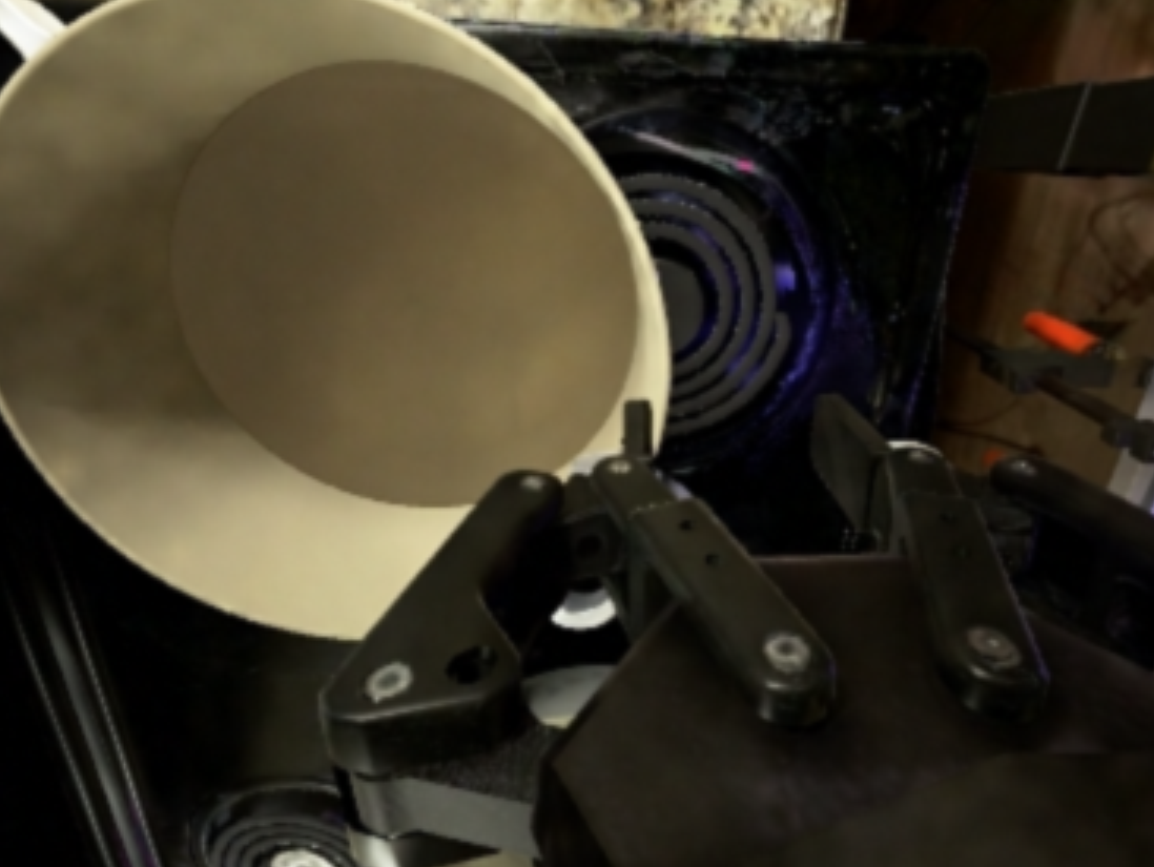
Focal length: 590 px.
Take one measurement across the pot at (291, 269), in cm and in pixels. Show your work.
True size ≈ 23.1 cm
Edge pixels: (0, 409), (529, 77)
Size in the image = √((529 - 0)² + (409 - 77)²) = 625 px
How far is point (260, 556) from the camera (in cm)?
26.6
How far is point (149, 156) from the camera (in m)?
0.239
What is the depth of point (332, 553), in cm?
28.2
